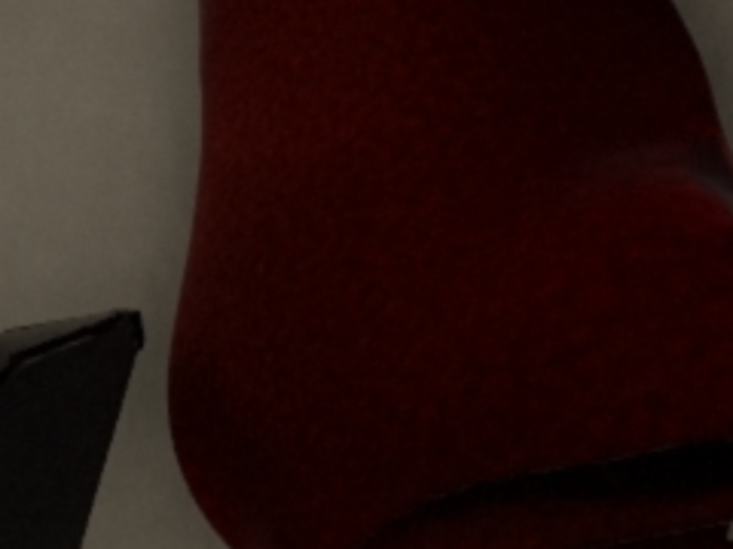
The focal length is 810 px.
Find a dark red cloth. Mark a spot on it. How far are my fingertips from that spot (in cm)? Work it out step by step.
Where the fingertips would meet: at (443, 325), depth ≈ 10.9 cm
Dark red cloth: at (594, 352), depth ≈ 7.5 cm
Forward = object depth - fingertip depth = 7.5 - 10.9 = -3.4 cm
Right of the fingertips ≈ 1.3 cm
Down from the fingertips ≈ -0.2 cm
Total distance = sqrt(forward^2 + right^2 + down^2) = sqrt((-3.4)^2 + 1.3^2 + (-0.2)^2) = 3.6 cm
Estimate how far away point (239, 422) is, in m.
0.100
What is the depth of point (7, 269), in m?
0.132
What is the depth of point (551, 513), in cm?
7.8
